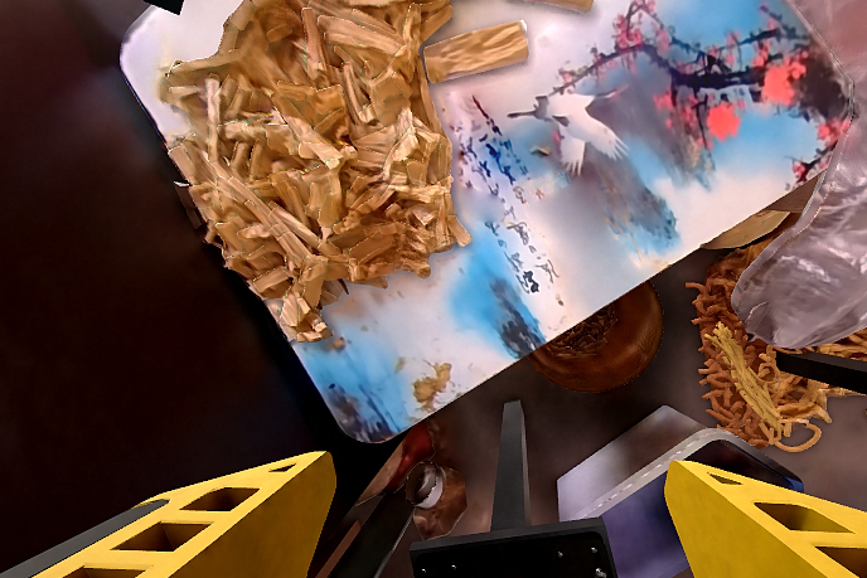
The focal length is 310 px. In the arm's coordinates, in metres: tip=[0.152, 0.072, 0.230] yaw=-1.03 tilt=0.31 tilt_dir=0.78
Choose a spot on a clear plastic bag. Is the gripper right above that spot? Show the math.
Clear plastic bag: pixel (866, 271)
Where the gripper would land: (510, 344)
Gap right in the image ≈ 0.294 m
Gap up in the image ≈ 0.067 m
Image right, in the arm's axes = (cos(yaw), sin(yaw)) = (cos(-1.03), sin(-1.03)) = (0.515, -0.857)
Image up, in the arm's axes = (-sin(yaw), cos(yaw)) = (0.857, 0.515)
Move = gap right × image right + gap up × image up = 0.294 × (0.515, -0.857) + 0.067 × (0.857, 0.515) = (0.209, -0.217) m
New position = tip + move = (0.152, 0.072) + (0.209, -0.217) = (0.361, -0.145) m
Distance to move = √(0.209² + (-0.217)²) = 0.301 m
Lined up (within 0.02 m)? 0.301 ≥ 0.02, so no
